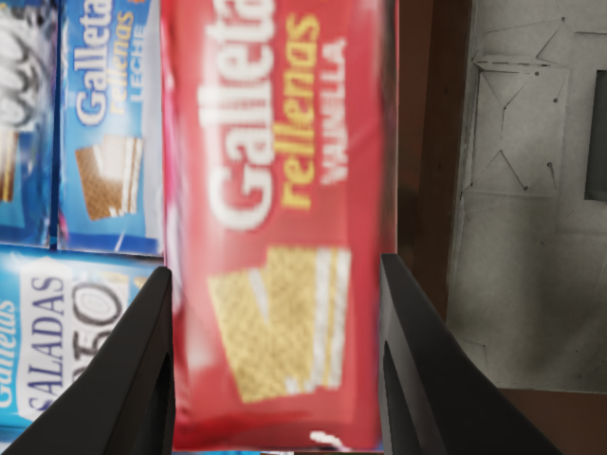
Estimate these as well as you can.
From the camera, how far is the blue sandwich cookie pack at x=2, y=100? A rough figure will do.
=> 26 cm
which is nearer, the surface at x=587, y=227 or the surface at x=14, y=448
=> the surface at x=14, y=448
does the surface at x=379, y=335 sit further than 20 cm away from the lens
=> no
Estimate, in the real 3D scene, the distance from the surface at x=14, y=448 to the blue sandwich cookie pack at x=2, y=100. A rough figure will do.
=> 20 cm
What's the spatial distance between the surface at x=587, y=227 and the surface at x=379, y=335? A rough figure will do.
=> 67 cm
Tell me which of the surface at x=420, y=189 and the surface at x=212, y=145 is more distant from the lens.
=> the surface at x=420, y=189
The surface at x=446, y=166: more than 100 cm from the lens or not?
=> no
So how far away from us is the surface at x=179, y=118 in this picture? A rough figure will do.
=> 13 cm
